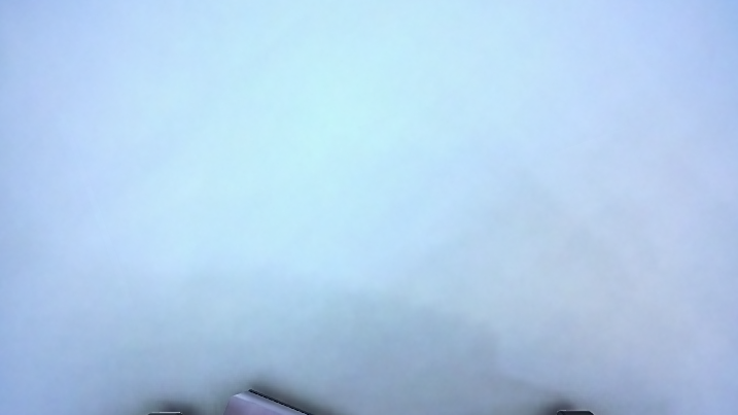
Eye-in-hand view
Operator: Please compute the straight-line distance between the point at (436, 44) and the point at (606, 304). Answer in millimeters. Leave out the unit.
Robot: 74
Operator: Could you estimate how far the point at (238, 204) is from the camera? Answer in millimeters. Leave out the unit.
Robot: 69
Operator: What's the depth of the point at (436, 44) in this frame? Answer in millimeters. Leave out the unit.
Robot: 69
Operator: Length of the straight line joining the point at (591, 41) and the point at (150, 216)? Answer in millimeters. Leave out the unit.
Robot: 114
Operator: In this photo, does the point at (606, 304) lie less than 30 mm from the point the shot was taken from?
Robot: no
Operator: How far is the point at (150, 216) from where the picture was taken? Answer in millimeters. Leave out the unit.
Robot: 68
